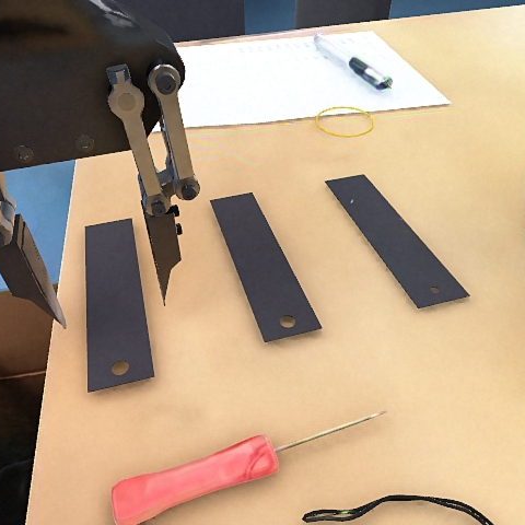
1. I want the one farther from the camera, the pen @ 382,80 or the black tag @ 120,302.
A. the pen B. the black tag
A
2. Teleop here, how wide is the black tag @ 120,302 so I can set the jaws?
A. 5.2 cm B. 3.1 cm
B
3. What's the z-distance of the black string @ 371,505 from the camera?
A. 9.6 cm B. 17.1 cm
B
4. Say how far the black tag @ 120,302 is from the black string @ 371,505.
A. 3.3 cm B. 15.5 cm C. 9.2 cm D. 5.5 cm
B
